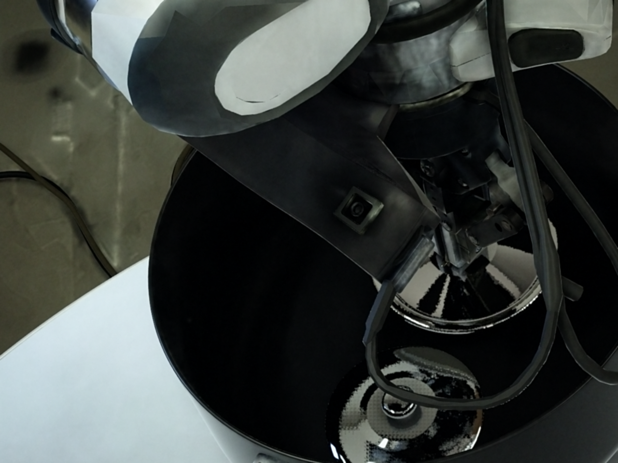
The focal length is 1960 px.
> Which has the lower depth value, the spot at (115,348) or the spot at (257,456)?
spot at (257,456)
> What's the straight distance from the spot at (248,328) over to the spot at (159,236)? Give it in cm. Just the number.
9.9
> Guess how far the spot at (248,328) is from the lens. Give it in cm. Just the number.
102.6
> Which is at less depth: the spot at (72,175) or the spot at (159,236)?
spot at (159,236)
> If you measured straight from the spot at (329,349) to the spot at (72,175) with a ruler, what would you get? Give it in cm. Just the number.
111.9
> Estimate the real-world distance between the spot at (115,348) and the spot at (257,456). Give it in cm. Just the number.
19.2
> I'd like the distance from the camera to the spot at (569,100). Give it in cm. Just the number.
96.6
> What distance is the spot at (329,349) from the camera at? Give it in cm. Just the number.
101.1
